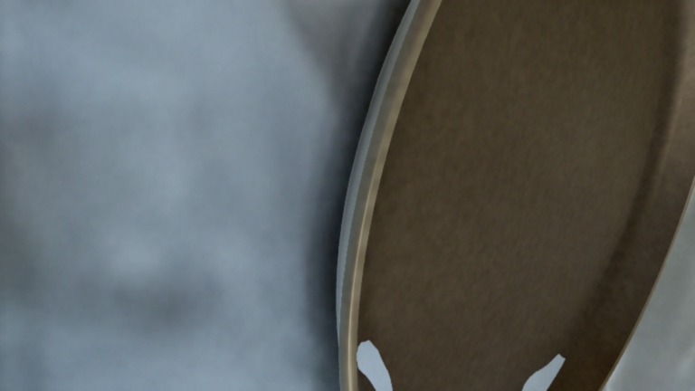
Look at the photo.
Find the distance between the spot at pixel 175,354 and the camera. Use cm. 11.1 cm
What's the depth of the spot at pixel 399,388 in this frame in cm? 17.7 cm
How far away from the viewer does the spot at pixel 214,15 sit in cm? 10.1 cm
